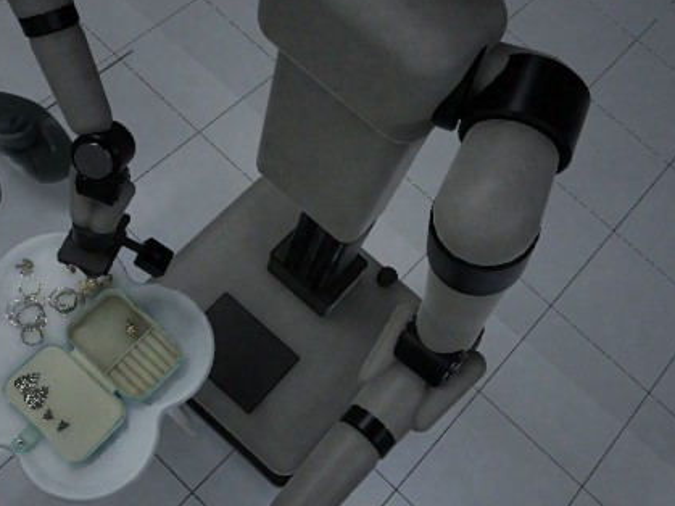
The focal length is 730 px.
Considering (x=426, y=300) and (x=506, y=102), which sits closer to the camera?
(x=506, y=102)

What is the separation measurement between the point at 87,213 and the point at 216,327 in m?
0.519

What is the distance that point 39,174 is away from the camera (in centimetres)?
152.6

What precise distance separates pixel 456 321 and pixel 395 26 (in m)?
0.281

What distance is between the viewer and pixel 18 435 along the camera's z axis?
1.014 m

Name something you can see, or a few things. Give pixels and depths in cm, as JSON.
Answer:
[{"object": "open jewelry box", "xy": [161, 350], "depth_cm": 108.8}]

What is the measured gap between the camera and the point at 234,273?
4.848 ft

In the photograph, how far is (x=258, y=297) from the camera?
1.468m

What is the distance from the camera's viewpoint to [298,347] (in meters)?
1.444

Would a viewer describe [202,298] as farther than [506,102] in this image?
Yes

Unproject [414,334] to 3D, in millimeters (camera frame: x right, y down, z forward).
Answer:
(81, 86, 774)

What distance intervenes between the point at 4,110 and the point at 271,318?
0.701 metres

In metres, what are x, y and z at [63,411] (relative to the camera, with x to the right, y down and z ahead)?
(-0.388, 0.225, 1.028)

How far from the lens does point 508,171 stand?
55.0cm

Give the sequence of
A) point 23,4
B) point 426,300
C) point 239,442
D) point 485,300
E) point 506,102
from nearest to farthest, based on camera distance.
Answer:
point 506,102 → point 485,300 → point 426,300 → point 23,4 → point 239,442

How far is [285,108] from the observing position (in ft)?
2.604

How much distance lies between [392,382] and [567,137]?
332 mm

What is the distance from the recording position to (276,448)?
136.1 cm
